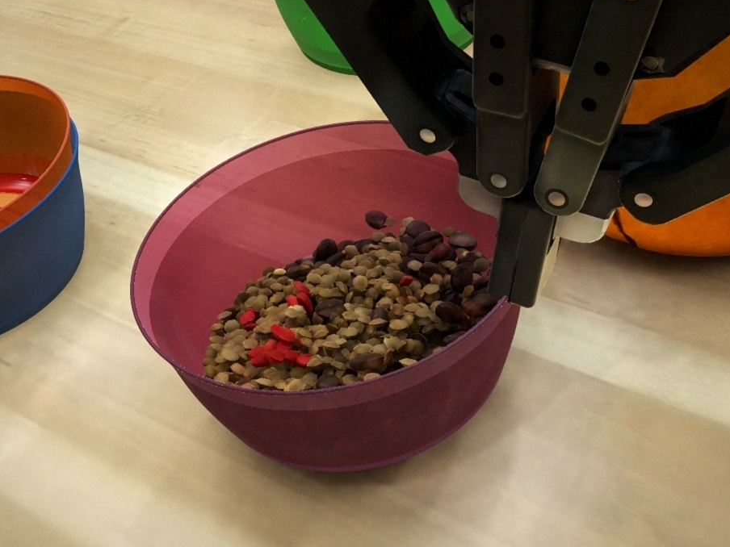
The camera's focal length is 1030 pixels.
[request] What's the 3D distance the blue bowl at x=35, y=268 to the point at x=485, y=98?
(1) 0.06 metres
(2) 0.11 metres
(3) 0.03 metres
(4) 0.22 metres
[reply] 4
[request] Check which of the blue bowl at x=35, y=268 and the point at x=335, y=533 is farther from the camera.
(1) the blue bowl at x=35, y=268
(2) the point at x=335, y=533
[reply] 1
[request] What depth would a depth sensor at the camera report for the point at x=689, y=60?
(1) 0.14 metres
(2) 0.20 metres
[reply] 2
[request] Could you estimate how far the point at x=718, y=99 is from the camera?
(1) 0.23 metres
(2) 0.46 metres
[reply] 1
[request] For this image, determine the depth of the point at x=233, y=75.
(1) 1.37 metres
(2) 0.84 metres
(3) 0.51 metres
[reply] 3
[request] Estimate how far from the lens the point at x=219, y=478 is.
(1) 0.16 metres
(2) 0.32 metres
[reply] 2
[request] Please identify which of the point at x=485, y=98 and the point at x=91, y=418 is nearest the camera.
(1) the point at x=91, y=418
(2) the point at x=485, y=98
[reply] 2
